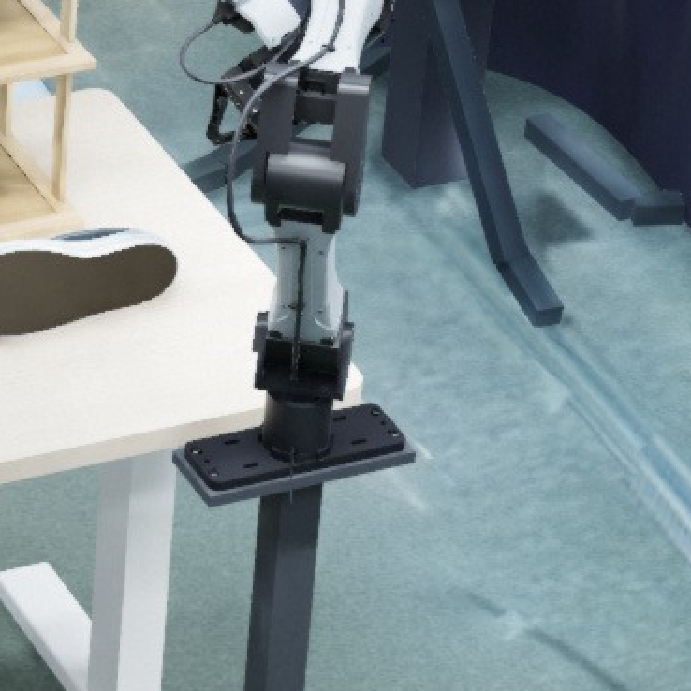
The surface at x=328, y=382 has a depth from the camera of 4.25 meters.
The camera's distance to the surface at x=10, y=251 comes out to 4.41 meters.
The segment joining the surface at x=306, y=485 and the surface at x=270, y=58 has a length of 0.39 meters.
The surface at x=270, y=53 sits 4.28 meters from the camera.
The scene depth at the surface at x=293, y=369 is 4.24 meters.
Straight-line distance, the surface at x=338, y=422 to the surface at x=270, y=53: 0.35 meters.
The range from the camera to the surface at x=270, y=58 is 4.28 meters.
